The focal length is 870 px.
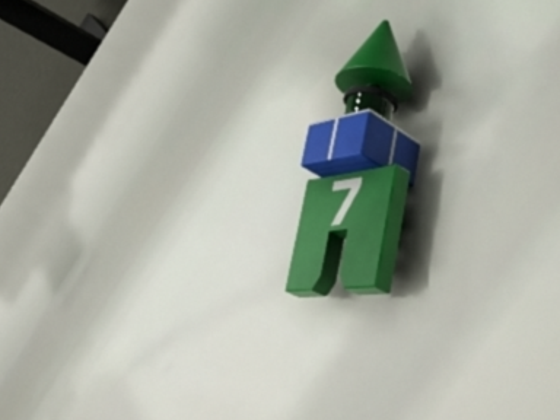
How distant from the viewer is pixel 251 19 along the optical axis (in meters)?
0.319

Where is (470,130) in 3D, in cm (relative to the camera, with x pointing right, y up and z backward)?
(4.9, 2.0, -22.2)

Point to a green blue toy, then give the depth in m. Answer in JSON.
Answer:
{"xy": [352, 207], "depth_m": 0.221}

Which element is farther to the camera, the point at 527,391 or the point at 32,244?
the point at 32,244

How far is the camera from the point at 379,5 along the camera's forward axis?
26.8 centimetres

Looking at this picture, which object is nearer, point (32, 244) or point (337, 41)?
point (337, 41)

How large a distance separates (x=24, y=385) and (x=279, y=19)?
17.3cm

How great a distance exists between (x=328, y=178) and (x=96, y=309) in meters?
0.130

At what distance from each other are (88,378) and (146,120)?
105 mm

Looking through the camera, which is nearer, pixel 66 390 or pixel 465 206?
pixel 465 206

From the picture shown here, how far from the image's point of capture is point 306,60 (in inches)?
11.20

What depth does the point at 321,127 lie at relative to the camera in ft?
0.753

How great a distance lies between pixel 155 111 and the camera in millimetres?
346

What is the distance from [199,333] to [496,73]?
0.121 m

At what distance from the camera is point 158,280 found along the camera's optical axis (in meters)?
0.300

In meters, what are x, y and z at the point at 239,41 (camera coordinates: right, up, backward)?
(-0.015, 0.062, -0.319)

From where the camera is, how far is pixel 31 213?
1.296 ft

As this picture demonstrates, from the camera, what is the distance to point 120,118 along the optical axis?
365 mm
